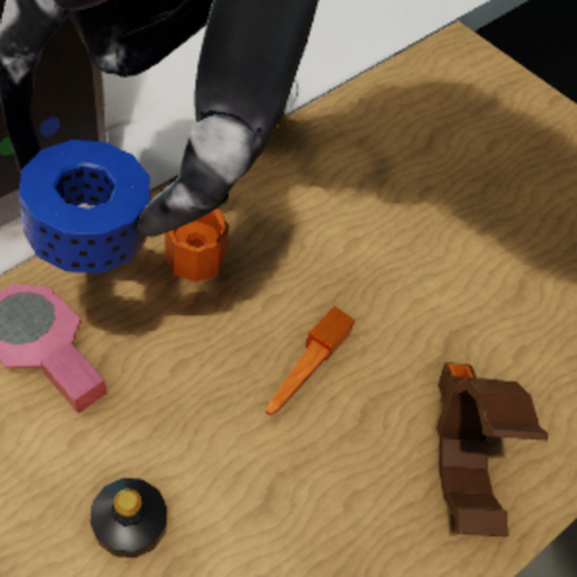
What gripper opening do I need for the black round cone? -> About 3.3 centimeters across.
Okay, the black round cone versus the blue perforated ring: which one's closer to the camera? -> Closer: the blue perforated ring
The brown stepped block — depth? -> 37.1 centimeters or so.
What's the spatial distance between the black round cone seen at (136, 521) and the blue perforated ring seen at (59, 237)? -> It comes to 13.2 centimeters.
